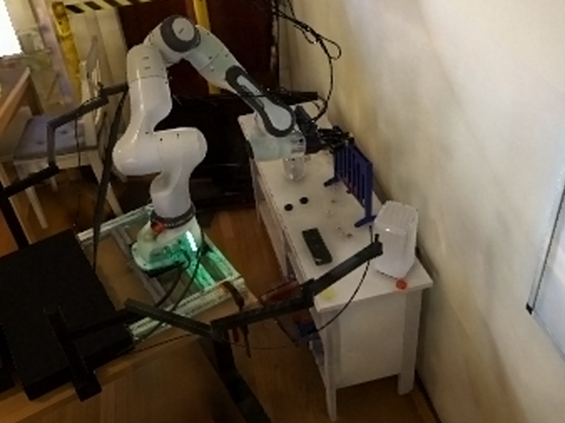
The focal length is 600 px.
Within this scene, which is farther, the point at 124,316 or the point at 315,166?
the point at 315,166

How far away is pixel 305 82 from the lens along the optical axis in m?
3.364

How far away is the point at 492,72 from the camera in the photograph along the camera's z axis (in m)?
1.320

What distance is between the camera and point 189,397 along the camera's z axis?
230.9 cm

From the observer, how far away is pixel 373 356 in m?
2.081

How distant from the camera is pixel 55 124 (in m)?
1.994

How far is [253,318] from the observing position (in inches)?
52.41

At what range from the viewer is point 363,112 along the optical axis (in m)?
2.345

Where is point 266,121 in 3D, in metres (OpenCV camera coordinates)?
(-0.052, -0.269, 1.779)

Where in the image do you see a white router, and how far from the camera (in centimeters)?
(397,234), 174.9 centimeters

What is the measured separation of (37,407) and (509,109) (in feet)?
4.269

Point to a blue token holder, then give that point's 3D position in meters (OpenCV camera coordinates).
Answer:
(348,159), at (0.218, -0.178, 2.069)

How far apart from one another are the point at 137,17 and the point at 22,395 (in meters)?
2.483

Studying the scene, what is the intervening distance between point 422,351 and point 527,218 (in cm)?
105.1

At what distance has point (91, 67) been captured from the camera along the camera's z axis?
2711mm

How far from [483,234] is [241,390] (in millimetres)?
1096

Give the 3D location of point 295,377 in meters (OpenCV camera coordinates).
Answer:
(0.042, 0.644, 2.353)
